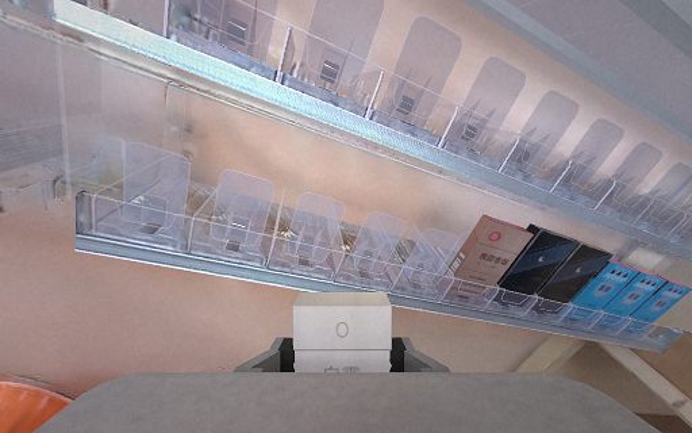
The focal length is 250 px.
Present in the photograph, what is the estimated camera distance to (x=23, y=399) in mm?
336

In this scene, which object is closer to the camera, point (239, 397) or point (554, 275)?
point (239, 397)

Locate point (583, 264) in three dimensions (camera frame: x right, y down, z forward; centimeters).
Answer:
(26.5, 5.4, 28.1)

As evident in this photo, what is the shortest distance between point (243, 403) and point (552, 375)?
12.4 cm

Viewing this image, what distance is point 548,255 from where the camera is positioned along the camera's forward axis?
265mm

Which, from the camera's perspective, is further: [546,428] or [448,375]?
[448,375]

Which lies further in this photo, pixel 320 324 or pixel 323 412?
pixel 320 324

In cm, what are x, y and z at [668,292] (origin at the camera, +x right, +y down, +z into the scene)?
(42.6, 10.1, 33.3)

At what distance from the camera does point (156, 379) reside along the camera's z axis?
0.336ft

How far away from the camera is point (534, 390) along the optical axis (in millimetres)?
96

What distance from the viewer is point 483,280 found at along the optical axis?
268 millimetres

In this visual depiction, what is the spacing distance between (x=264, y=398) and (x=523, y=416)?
0.090 meters

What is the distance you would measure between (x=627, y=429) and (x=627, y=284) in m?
0.355

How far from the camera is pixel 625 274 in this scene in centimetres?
30.0

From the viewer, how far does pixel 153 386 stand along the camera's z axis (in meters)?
0.099

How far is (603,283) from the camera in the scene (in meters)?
0.302

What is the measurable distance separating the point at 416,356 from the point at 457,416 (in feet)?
0.160
